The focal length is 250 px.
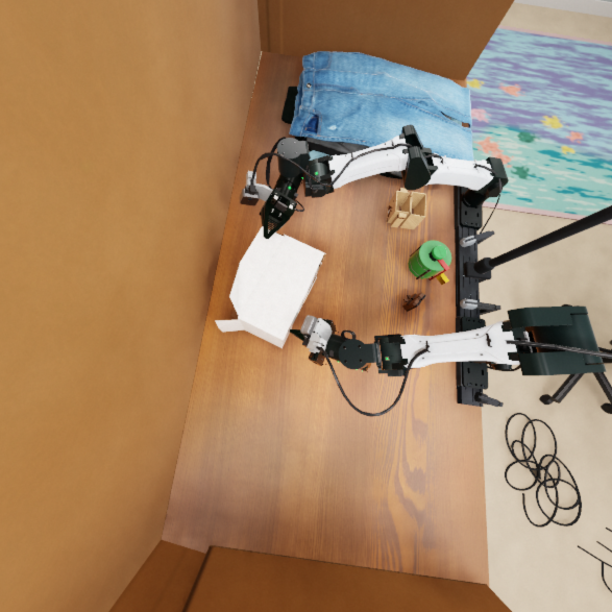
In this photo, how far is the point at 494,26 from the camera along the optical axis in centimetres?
88.0

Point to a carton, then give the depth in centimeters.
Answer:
[267, 279], 60.7 centimeters

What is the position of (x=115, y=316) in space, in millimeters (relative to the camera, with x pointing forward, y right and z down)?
(337, -266, 15)

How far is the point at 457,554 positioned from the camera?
627mm

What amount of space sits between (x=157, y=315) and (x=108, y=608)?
496 millimetres

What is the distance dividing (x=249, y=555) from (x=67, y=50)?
0.90 m

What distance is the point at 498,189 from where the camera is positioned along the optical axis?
741 mm

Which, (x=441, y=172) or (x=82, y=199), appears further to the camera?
(x=441, y=172)

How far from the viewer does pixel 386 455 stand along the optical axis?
2.194 ft

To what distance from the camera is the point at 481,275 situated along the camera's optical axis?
78.4cm

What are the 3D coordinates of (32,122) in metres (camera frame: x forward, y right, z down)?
(0.210, -0.236, -0.158)

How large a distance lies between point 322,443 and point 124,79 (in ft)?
2.57

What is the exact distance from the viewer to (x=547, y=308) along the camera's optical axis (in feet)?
1.18

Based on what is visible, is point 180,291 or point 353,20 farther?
point 353,20

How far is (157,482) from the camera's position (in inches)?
20.70

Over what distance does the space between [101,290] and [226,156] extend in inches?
23.24

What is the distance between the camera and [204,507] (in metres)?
0.60

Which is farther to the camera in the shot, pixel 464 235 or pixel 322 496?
pixel 464 235
